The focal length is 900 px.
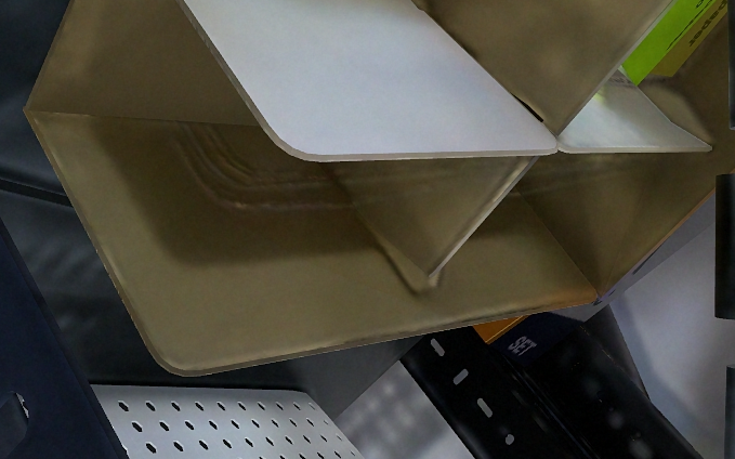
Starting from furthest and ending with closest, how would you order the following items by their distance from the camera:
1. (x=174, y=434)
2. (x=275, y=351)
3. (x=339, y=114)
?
1. (x=174, y=434)
2. (x=275, y=351)
3. (x=339, y=114)

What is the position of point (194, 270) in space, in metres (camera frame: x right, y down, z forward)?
(-0.041, 0.010, 0.216)

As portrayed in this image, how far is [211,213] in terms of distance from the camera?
0.234 metres

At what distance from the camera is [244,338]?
209 millimetres

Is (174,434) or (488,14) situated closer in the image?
(488,14)

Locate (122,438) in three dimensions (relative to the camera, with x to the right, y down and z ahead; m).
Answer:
(-0.088, 0.075, 0.323)

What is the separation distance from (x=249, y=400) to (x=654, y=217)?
20.7 centimetres

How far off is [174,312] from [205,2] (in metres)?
0.068

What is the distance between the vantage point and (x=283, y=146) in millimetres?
171

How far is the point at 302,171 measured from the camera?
27.4 cm

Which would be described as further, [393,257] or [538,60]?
[393,257]

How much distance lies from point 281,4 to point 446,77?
45 mm

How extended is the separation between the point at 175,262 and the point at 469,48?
9.7 centimetres

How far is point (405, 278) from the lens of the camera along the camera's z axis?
26.0 cm

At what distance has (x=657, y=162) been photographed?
29.0 cm

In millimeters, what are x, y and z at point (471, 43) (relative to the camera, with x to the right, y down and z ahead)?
(28, -50, 243)

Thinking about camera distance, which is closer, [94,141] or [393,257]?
[94,141]

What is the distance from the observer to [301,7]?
0.703 ft

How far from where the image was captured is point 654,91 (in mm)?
292

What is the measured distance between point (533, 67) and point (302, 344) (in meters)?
0.092

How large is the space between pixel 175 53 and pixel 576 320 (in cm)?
27.3

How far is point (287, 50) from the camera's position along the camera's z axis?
0.196m

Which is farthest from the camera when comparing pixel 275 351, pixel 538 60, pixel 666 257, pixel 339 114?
pixel 666 257
